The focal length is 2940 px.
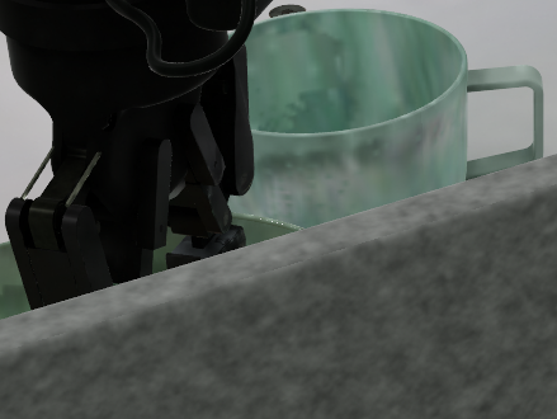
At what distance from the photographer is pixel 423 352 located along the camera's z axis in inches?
26.18

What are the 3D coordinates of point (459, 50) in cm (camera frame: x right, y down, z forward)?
(7.9, -6.9, 127.9)

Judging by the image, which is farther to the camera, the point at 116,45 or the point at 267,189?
the point at 267,189

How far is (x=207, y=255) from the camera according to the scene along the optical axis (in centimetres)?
107.6

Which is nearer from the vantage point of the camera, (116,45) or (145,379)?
(145,379)

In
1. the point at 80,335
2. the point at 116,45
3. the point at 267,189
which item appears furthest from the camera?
the point at 267,189

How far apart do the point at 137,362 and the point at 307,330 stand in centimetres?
4.0

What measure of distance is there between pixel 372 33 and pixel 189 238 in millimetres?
266

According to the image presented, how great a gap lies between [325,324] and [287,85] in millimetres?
694

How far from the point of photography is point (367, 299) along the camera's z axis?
0.652 m

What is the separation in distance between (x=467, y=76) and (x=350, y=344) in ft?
2.044

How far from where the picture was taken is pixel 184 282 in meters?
0.639

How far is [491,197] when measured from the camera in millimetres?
660

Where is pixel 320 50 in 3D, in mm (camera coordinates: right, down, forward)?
(19, -72, 1335)

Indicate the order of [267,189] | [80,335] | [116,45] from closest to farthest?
1. [80,335]
2. [116,45]
3. [267,189]

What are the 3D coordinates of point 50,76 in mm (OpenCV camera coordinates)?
(-76, -44, 974)

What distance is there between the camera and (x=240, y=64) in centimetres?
106.4

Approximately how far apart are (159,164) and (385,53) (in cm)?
34.7

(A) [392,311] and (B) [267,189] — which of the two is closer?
(A) [392,311]

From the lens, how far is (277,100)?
134.0cm

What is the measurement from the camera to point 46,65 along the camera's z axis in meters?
0.973

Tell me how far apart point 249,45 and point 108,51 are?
1.194ft

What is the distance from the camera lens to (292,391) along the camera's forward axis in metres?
0.654
